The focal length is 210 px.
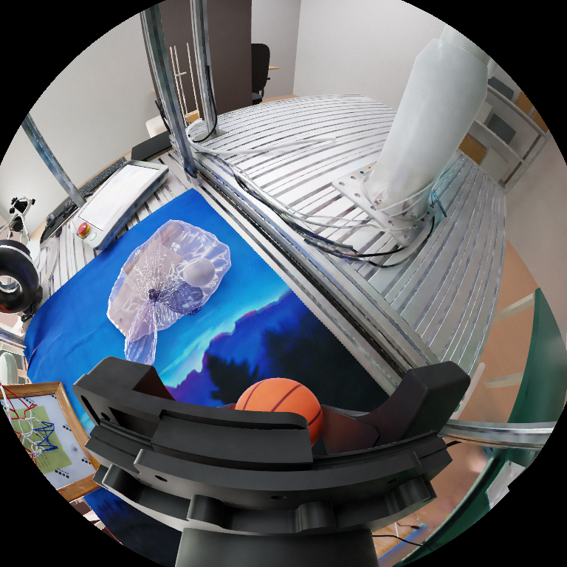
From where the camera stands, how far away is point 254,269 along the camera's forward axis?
1.359ft

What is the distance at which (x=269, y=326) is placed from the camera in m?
0.368

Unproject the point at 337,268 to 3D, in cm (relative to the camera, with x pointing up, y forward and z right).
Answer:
(2.6, 35.5, 9.2)

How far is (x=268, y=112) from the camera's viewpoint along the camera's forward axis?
623 millimetres

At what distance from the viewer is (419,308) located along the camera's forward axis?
1.039 ft

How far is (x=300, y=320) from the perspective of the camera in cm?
37.6

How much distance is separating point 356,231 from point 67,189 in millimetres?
836

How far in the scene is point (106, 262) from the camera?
405 mm

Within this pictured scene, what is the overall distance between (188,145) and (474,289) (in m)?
0.772

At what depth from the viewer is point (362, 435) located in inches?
2.58

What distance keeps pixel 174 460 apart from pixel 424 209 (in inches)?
20.53

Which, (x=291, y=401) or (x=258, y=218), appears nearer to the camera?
(x=291, y=401)

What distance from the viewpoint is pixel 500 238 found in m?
0.437

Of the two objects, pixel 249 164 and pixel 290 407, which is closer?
pixel 290 407

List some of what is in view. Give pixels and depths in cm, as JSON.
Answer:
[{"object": "white teach pendant tablet", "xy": [125, 191], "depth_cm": 45.5}, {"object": "thick white cable", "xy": [286, 145], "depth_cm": 47.2}, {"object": "plastic bag", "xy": [167, 275], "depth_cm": 33.6}]

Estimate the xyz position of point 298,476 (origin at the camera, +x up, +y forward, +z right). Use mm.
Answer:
(-29, 22, 2)

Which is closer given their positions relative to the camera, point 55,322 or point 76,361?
point 76,361

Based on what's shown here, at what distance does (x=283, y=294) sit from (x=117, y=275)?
396 millimetres
